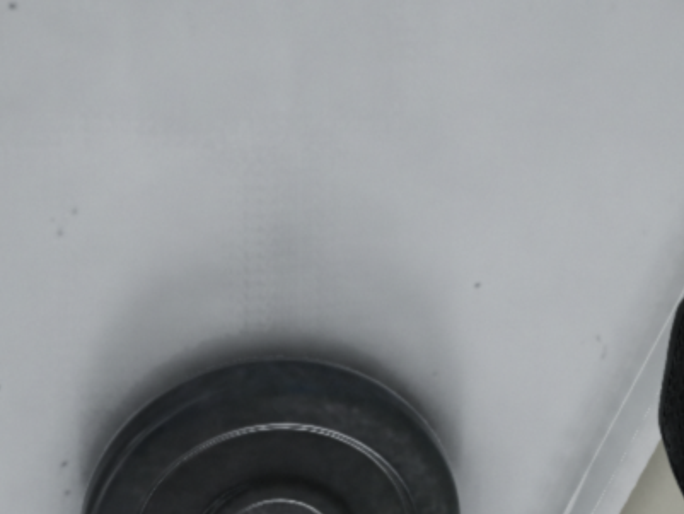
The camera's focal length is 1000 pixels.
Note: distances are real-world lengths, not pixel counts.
Please give distance of the point at column 398, row 74 from the point at column 313, row 434. No need to be exact.
Answer: 0.08 m
Distance between the point at column 490, row 79 and the point at column 657, row 142 please
No need to be exact.
Answer: 0.04 m
Report the point-to-point distance between the point at column 434, row 14 and the point at column 186, row 255. No need to be exact.
Answer: 0.08 m
Range to the point at column 186, row 255? No need to be exact.
Answer: 0.22 m
The point at column 313, row 434 is how far from the camera? No need to be exact.
Answer: 0.23 m
i need the depth for the point at column 434, row 14
No need to be exact.
Answer: 0.21 m
